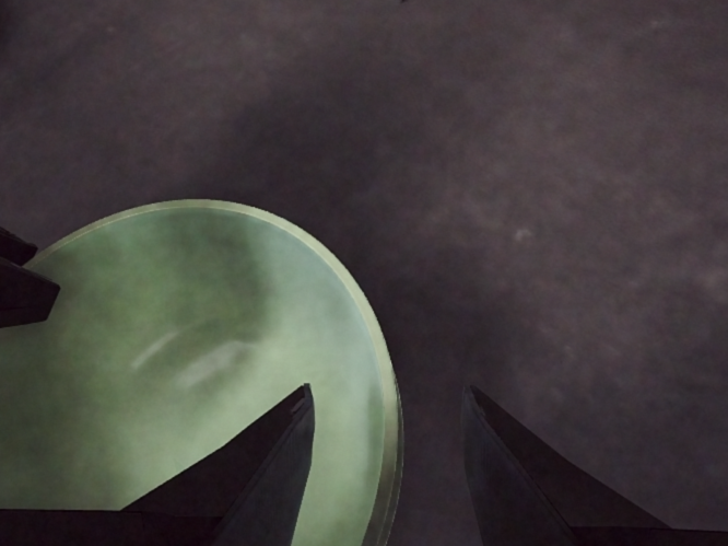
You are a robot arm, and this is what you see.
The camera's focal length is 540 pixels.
the point at [355, 341] vs the point at [113, 20] farther	The point at [113, 20].
Euclidean distance the point at [504, 361] to the point at [48, 91]	277 millimeters.
the point at [316, 247] camera range	145 millimeters.
estimated 3D distance, the point at [374, 82] to the point at [316, 247]	153 millimeters.
depth order the point at [467, 176] vs the point at [48, 91] - farther	The point at [48, 91].
farther from lens, the point at [374, 82] or the point at [504, 361]	The point at [374, 82].
the point at [467, 176]–the point at [355, 341] distance	113 millimeters.
